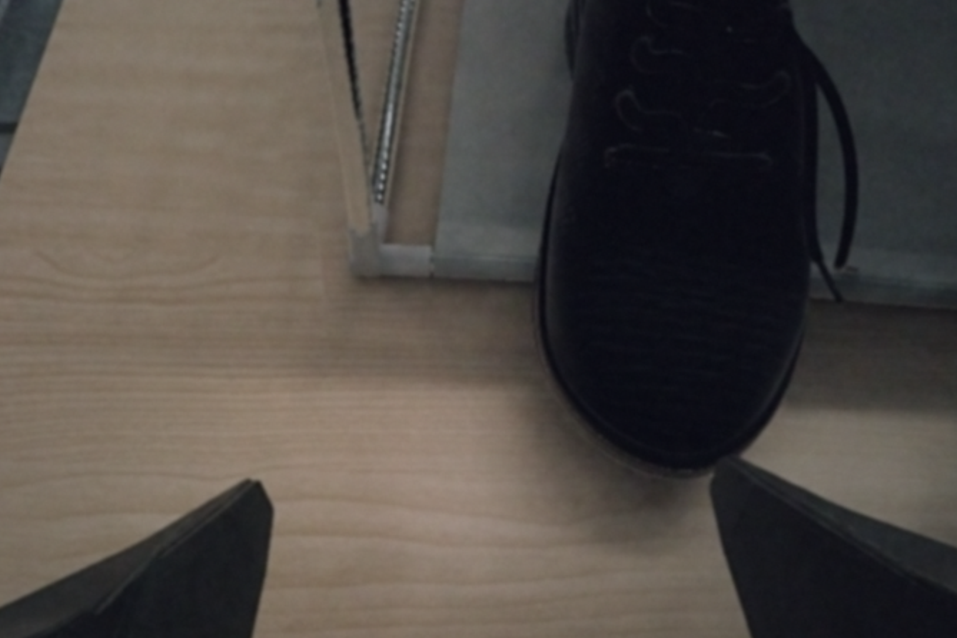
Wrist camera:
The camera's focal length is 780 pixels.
So how far away from us is the black sneaker at (638, 222) in this picture in centimeters? A rough figure will do.
25 cm
For alignment with the black sneaker at (638, 222), what lateral step should the arm take in centimeters? A rough figure will do.
5 cm to the right
Determine whether the spot at pixel (770, 73) or the spot at pixel (900, 346) is closer to the gripper's fingertip.
the spot at pixel (770, 73)
The spot at pixel (517, 326) right of the gripper?
yep
How far should the end effector advance along its axis to be level with the spot at pixel (517, 326) in centimeters? A rough figure will do.
14 cm
